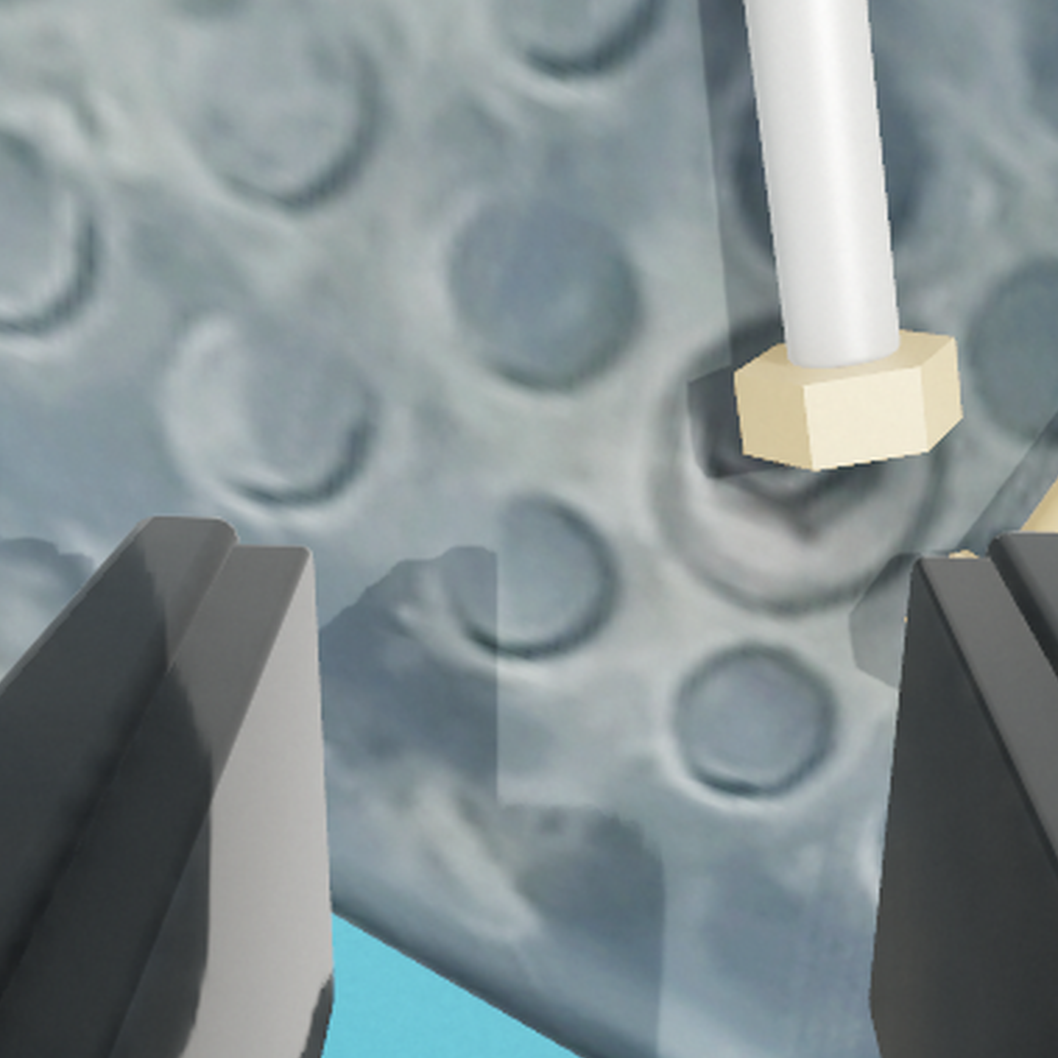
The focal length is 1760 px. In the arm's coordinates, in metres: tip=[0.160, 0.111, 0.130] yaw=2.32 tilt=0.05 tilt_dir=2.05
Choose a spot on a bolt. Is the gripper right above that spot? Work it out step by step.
Bolt: at (802, 26)
Where the gripper would land: (561, 371)
Offset right in the picture ≈ 0.015 m
Offset up in the picture ≈ 0.026 m
Picture right, in the arm's axes = (cos(yaw), sin(yaw)) = (cos(2.32), sin(2.32)) = (-0.681, 0.732)
Picture up, in the arm's axes = (-sin(yaw), cos(yaw)) = (-0.732, -0.681)
Move = offset right · picture right + offset up · picture up = 0.015 · (-0.681, 0.732) + 0.026 · (-0.732, -0.681) = (-0.029, -0.007) m
Goal = tip + move = (0.160, 0.111) + (-0.029, -0.007) = (0.131, 0.104) m
Length of the move = √((-0.029)² + (-0.007)²) = 0.030 m
Lined up (within 0.02 m)? 0.030 ≥ 0.02, so no
